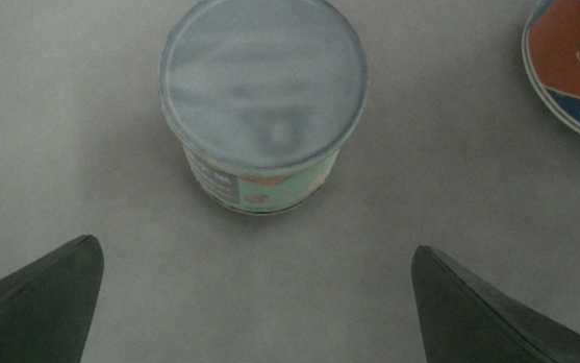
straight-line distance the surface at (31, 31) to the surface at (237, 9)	0.125 metres
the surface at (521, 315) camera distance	0.099 metres
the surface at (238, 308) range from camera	0.208 metres
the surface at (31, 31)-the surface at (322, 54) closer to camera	The surface at (322, 54)
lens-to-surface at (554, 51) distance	0.209 metres
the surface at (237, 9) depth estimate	0.171 metres
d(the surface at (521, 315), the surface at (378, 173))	0.132 metres
